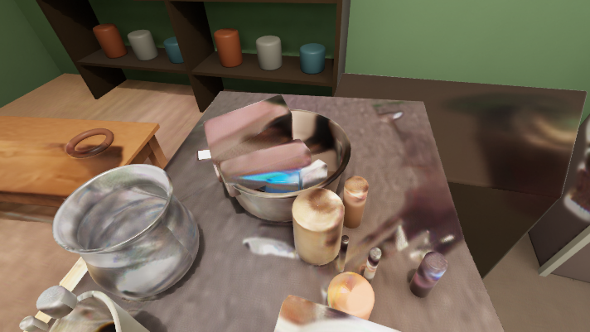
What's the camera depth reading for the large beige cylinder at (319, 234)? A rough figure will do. 12 in
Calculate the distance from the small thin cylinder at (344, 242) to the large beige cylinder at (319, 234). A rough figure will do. 1 in
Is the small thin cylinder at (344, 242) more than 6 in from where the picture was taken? Yes
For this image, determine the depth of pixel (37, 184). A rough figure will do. 44 in
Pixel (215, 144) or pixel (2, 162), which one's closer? Pixel (215, 144)
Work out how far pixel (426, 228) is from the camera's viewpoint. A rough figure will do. 15 in
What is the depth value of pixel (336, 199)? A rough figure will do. 12 in
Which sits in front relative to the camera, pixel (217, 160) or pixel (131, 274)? Pixel (131, 274)
